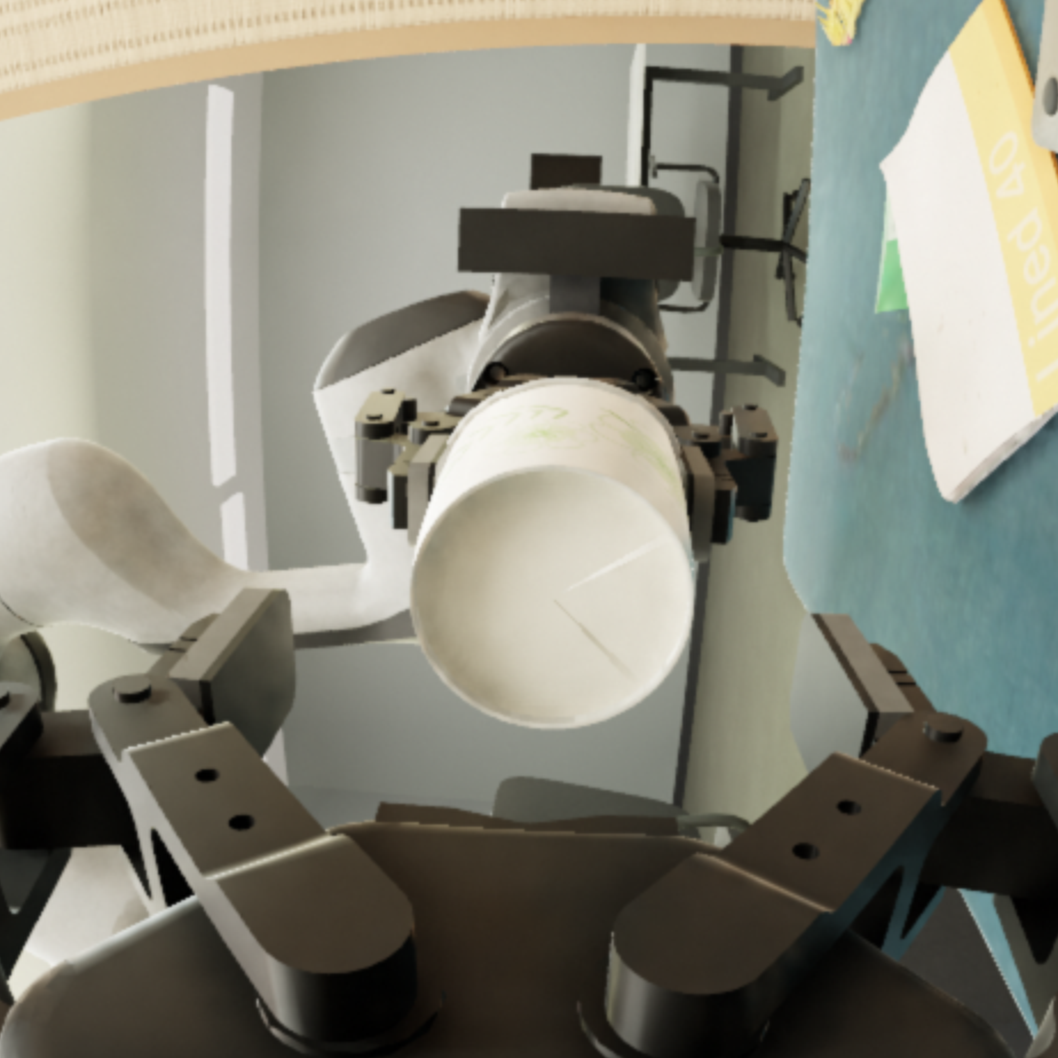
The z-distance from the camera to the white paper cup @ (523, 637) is 17.6 centimetres.
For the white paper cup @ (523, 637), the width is 5.0 centimetres.
